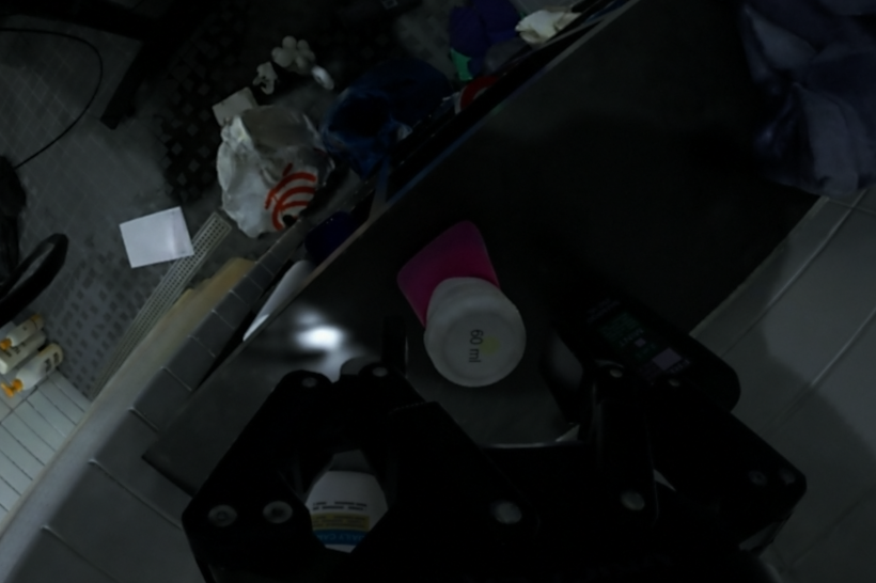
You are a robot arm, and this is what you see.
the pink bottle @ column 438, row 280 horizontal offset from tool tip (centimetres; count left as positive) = 1
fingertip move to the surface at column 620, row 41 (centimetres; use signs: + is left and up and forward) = (-10, 14, 10)
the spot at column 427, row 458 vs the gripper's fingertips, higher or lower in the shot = lower
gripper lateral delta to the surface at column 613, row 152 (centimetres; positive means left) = -10
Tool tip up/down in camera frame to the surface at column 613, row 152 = up
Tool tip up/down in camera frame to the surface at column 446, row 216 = up
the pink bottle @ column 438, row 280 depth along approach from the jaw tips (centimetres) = 4
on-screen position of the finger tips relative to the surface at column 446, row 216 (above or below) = below
